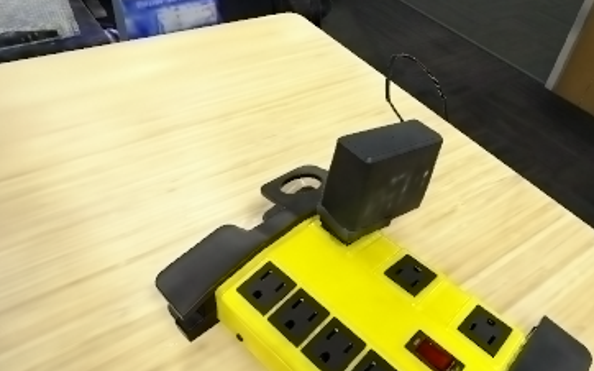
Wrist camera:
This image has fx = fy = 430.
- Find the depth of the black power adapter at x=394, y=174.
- Around 26.3 cm.
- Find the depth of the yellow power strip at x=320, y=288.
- Around 25.7 cm.
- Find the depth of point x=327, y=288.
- Around 25.7 cm.
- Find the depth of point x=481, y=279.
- Around 31.0 cm.
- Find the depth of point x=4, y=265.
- Around 32.7 cm.
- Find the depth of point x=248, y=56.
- Around 56.3 cm.
